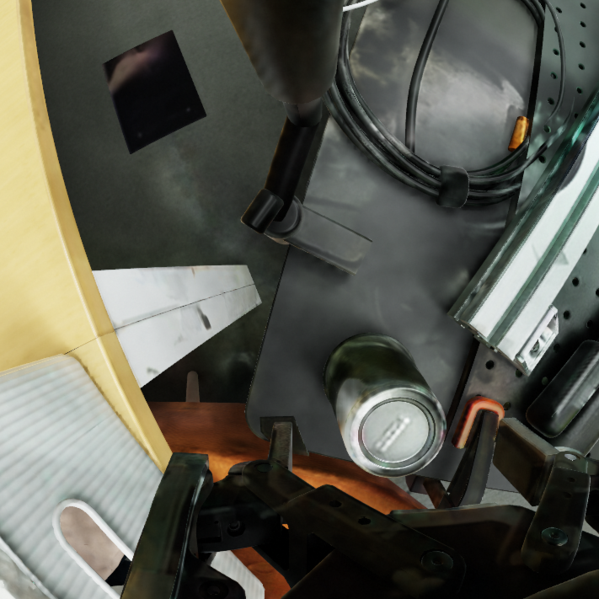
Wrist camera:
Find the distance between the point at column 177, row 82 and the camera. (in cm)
approximately 97.0 centimetres

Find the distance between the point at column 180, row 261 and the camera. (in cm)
approximately 101.5 centimetres

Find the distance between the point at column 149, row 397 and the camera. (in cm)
approximately 105.2 centimetres

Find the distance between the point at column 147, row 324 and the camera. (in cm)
approximately 36.2 centimetres

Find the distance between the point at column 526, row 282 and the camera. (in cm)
approximately 21.2 centimetres

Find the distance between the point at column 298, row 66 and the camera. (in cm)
approximately 9.3 centimetres

